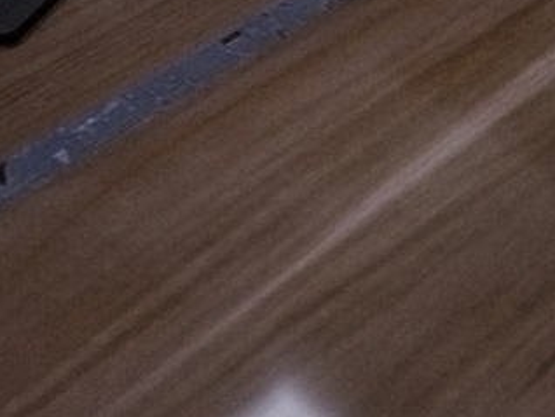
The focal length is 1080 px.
The z-distance from the camera to the surface at x=32, y=259 is 354 mm.
Relative to the camera, the surface at x=53, y=88 is deeper than the surface at x=205, y=278 by 64 mm.
In the comparison between the surface at x=63, y=271 and the surface at x=138, y=86, the closer to the camera is the surface at x=63, y=271.
The straight-line distance between the surface at x=205, y=278 and the surface at x=32, y=259 is 57 mm.
From the viewpoint of this photo, the surface at x=304, y=239 is 361 mm away.
